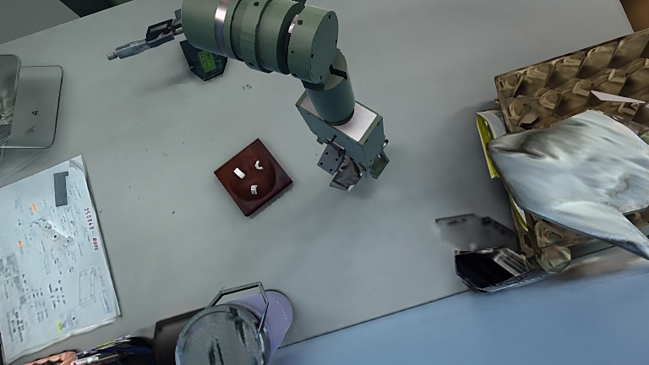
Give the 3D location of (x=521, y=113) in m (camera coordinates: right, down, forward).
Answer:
(0.279, -0.097, 0.545)

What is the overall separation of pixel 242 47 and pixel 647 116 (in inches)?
22.86

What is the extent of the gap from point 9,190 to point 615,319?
95.3 centimetres

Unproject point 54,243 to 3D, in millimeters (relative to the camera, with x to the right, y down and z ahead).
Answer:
(-500, 114, 715)

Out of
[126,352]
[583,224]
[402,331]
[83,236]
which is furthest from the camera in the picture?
[83,236]

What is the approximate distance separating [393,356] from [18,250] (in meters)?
0.71

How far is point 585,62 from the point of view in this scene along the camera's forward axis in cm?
57.8

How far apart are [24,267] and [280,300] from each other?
0.49 m

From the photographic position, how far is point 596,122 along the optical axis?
1.585ft

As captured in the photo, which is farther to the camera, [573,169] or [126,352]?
[126,352]

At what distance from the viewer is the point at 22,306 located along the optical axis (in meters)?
0.70

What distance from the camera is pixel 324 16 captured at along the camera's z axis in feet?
0.91

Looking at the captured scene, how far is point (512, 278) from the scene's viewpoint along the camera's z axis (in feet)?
1.91

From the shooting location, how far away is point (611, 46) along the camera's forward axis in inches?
21.50

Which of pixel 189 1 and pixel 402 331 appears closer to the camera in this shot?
pixel 189 1

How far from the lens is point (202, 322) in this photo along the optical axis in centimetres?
43.0

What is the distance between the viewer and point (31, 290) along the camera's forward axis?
0.70 metres

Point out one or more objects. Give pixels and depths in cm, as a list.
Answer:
- paper sheet (51,239): 71.7 cm
- black case (493,271): 59.5 cm
- crumpled white sheet (559,166): 47.2 cm
- brown wooden block (268,189): 68.1 cm
